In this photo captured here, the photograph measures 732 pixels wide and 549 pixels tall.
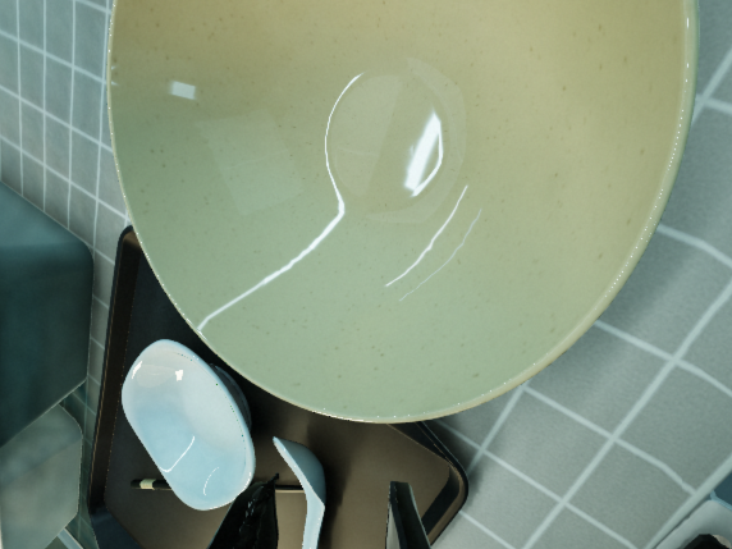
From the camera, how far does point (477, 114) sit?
17.6 centimetres

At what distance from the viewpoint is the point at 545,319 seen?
12.8cm

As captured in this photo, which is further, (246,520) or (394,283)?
(394,283)

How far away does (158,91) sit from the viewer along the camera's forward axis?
0.635ft

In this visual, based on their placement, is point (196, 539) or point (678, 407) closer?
point (678, 407)

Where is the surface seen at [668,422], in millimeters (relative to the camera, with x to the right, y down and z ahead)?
(136, 66, 183)

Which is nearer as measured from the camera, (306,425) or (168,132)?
(168,132)

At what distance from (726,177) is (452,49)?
118 millimetres

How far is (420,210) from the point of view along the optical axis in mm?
202

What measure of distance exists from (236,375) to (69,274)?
17.5 cm

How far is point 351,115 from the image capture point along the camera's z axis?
209mm

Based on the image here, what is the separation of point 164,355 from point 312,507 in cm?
15.4

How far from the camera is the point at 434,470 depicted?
0.243 metres

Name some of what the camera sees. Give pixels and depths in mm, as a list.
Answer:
- small white bowl (168, 379): 329 mm
- white spoon (314, 477): 251 mm

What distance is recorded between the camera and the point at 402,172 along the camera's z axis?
0.665 ft

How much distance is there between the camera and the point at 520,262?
0.151m

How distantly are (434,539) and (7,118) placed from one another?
1.664 feet

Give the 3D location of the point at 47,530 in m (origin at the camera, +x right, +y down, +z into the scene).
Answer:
(-0.364, 0.293, 0.467)
